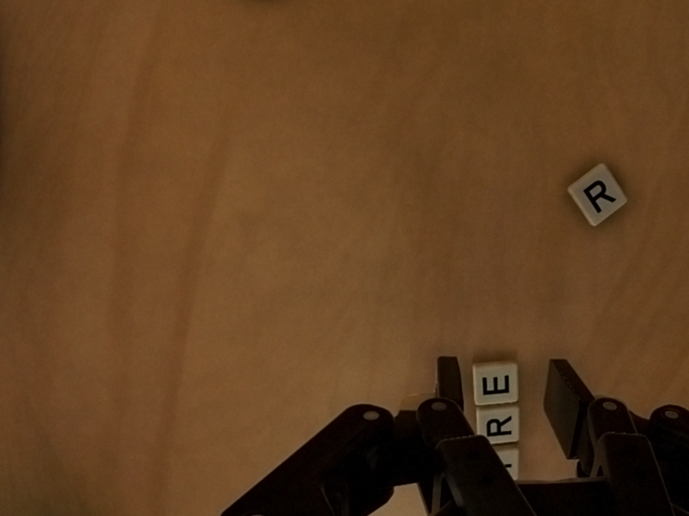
Looking through the camera, the point at [39, 77] is about 0.194 m away.
Relative to the camera, the point at [237, 464] sits at a depth of 0.211 m.
Seen from the camera, the point at [356, 208] lies at a depth of 0.178 m.
